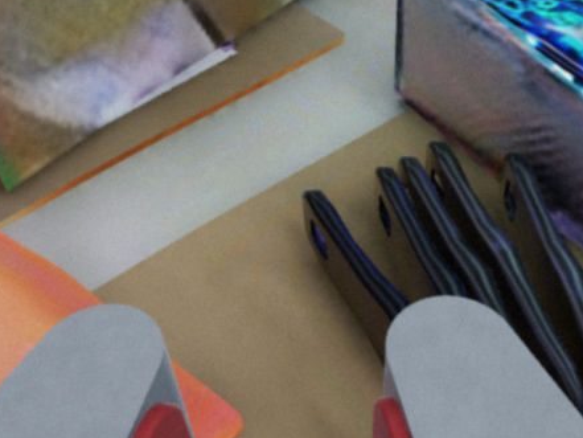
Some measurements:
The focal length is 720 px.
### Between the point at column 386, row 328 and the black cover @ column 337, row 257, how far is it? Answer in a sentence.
It's about 2.7cm.

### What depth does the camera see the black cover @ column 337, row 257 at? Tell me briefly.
20.2cm, roughly.

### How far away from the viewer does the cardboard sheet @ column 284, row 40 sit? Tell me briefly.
Depth: 31.2cm.

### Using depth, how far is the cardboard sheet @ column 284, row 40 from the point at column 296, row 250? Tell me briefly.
Looks like 11.9cm.

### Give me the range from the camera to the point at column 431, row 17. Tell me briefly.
Around 23.8cm.

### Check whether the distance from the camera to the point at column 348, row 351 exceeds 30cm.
No.

